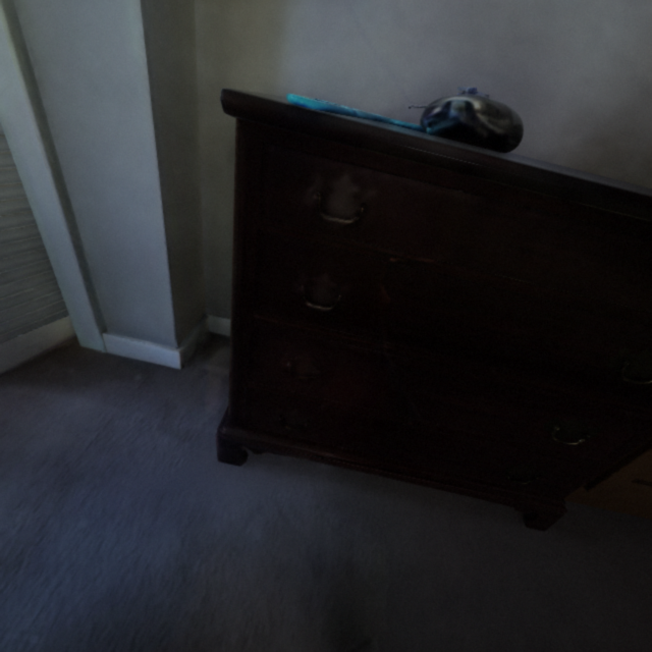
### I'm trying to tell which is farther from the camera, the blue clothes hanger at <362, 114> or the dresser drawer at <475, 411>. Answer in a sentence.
Depth comparison of the blue clothes hanger at <362, 114> and the dresser drawer at <475, 411>: the farther is the dresser drawer.

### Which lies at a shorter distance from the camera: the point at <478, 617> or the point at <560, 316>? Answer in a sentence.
Out of the point at <478, 617> and the point at <560, 316>, closest to the camera is the point at <560, 316>.

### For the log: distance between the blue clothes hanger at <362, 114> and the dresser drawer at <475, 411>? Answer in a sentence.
A string stretched from the blue clothes hanger at <362, 114> to the dresser drawer at <475, 411> would measure 0.556 metres.

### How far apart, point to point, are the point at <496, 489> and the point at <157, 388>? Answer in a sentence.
A string stretched from the point at <496, 489> to the point at <157, 388> would measure 0.970 metres.

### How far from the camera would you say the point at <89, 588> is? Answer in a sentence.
By my estimate, the point at <89, 588> is 0.561 metres from the camera.

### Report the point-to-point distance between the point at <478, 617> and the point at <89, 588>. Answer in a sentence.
The vector from the point at <478, 617> to the point at <89, 588> has a length of 0.769 metres.

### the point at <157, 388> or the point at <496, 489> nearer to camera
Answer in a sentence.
Looking at the point at <157, 388> and the point at <496, 489>, the camera sits closer to the point at <496, 489>.

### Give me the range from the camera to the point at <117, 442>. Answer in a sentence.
The estimated depth of the point at <117, 442> from the camera is 0.778 metres.

